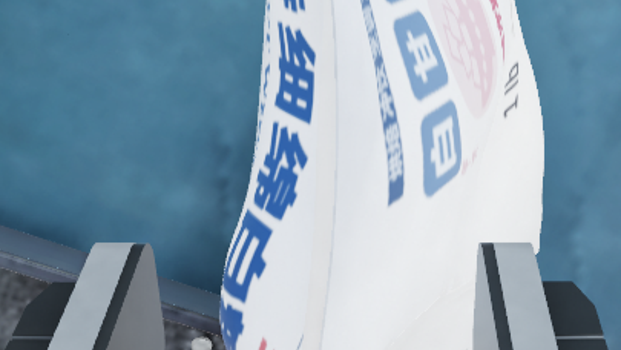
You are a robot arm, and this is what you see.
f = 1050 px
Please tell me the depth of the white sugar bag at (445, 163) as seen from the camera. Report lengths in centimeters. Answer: 16.8 cm, roughly.
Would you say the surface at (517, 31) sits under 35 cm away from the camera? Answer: Yes.
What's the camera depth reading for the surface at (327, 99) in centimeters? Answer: That's 11.5 cm.
